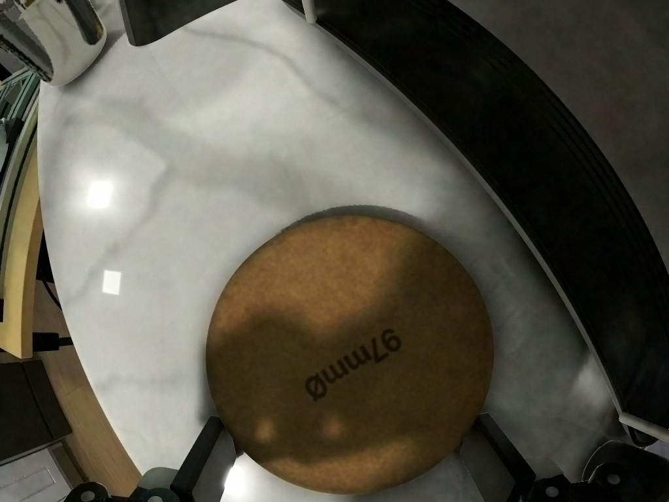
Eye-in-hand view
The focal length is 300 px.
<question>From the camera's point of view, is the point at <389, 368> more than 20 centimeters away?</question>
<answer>no</answer>
